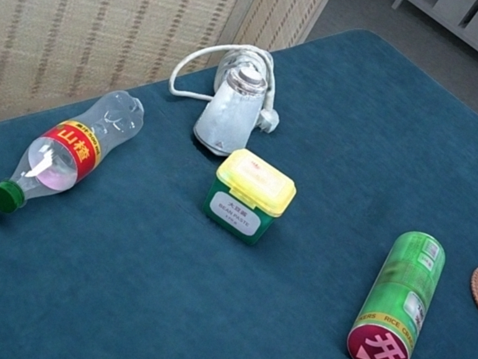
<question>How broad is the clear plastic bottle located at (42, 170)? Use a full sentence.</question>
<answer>Width-wise, the clear plastic bottle located at (42, 170) comes in at 6.1 cm.</answer>
